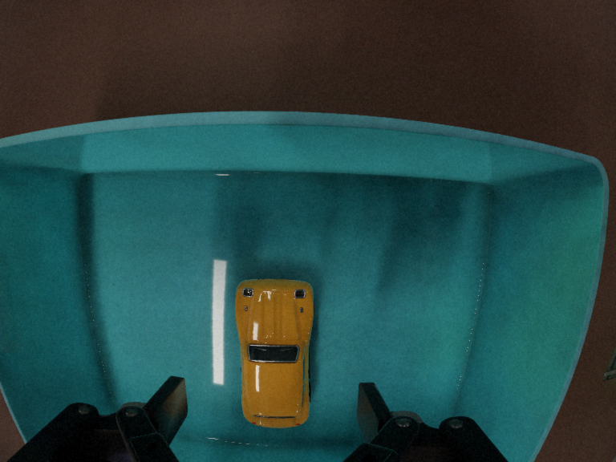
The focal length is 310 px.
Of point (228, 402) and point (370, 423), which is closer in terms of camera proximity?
point (370, 423)

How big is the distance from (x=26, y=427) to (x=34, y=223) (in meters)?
0.131

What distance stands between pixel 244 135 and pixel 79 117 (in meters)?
0.178

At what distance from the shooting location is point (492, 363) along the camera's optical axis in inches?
7.19

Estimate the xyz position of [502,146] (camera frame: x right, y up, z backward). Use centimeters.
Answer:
(7.3, 3.2, -10.0)

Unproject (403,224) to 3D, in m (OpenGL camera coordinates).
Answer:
(0.062, 0.004, -0.198)

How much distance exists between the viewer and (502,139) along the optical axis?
9.7 cm

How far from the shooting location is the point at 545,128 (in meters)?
0.199

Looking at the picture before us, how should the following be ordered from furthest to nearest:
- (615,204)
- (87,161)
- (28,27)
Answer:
1. (615,204)
2. (28,27)
3. (87,161)

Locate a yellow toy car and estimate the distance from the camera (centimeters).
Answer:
(269,364), 16.6 centimeters

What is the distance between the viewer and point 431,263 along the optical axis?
20.2 cm

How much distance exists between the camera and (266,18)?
182 millimetres

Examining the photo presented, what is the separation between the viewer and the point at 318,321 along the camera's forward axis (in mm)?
203

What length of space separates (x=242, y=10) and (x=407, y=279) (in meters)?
0.220

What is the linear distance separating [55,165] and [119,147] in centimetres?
7.8

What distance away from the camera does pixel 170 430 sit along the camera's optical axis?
106 millimetres

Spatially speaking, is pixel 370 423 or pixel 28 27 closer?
pixel 370 423

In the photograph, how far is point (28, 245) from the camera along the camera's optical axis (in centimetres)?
13.7
